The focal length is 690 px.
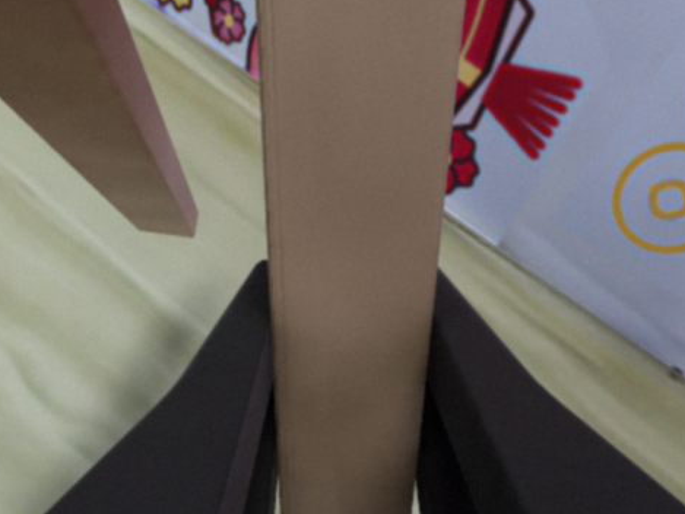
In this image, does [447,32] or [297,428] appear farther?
[297,428]

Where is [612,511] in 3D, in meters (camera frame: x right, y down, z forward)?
(0.019, 0.018, 0.051)

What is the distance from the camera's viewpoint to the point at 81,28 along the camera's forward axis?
0.079 m

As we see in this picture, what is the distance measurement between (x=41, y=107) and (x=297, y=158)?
0.067m

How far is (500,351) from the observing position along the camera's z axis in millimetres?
72

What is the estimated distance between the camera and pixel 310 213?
7.0cm

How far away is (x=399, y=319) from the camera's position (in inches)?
3.06

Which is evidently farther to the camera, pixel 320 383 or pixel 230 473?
pixel 320 383

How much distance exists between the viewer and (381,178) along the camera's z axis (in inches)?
2.67

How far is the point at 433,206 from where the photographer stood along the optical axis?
0.070 meters

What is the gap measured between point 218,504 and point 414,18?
0.139ft

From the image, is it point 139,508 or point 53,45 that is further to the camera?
point 53,45

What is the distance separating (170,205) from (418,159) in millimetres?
140

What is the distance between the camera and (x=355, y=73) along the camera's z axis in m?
0.062

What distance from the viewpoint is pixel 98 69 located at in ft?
0.301

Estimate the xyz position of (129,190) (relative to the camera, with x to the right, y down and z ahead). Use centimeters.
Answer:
(-5.6, -1.8, 18.0)

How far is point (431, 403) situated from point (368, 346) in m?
0.017

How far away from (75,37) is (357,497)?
6.9 cm

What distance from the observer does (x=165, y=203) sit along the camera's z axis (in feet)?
0.635

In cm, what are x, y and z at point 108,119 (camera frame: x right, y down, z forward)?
(-4.0, -2.3, 11.5)
